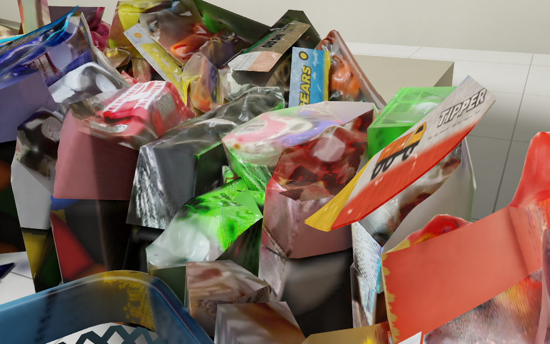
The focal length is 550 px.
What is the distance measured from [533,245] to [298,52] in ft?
2.111

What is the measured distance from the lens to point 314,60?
0.844 m

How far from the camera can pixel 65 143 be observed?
0.593 metres

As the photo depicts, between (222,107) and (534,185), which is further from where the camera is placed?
(222,107)

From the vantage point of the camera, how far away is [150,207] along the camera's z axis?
56.8cm

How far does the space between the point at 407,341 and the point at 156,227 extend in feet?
1.279

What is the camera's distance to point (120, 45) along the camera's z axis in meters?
1.117

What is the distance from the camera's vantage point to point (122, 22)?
108.6 cm

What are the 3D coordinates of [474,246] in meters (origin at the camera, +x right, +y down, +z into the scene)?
(0.101, 0.038, 0.282)

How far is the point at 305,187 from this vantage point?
1.493 feet

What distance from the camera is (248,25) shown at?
111.6cm

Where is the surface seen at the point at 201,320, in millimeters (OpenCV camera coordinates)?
(-54, 109, 408)

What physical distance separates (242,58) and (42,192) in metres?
0.415

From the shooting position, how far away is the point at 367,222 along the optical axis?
1.422 feet

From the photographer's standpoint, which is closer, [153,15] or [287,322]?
[287,322]

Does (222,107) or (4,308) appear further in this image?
(222,107)

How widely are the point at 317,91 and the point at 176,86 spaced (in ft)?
0.880
